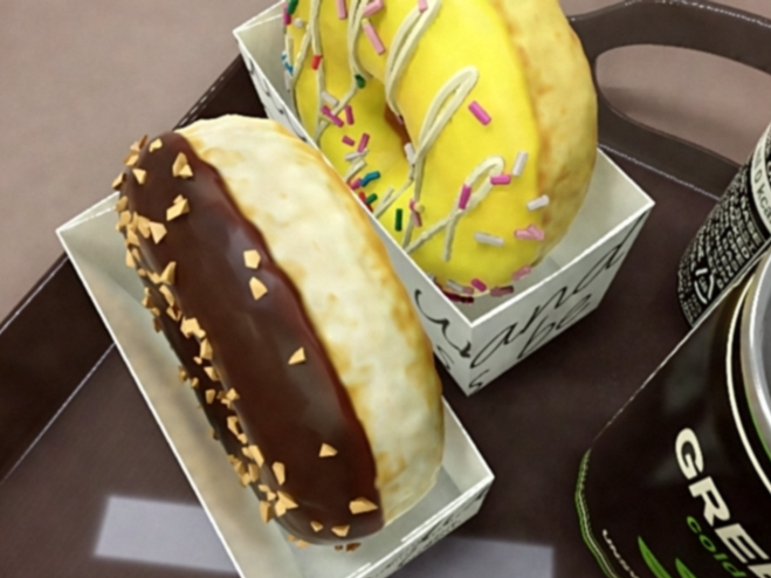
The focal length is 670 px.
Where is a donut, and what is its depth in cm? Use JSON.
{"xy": [228, 199], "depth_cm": 10.9}
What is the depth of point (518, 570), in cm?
17.7
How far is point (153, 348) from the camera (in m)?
0.179
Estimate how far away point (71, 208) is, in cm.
23.6
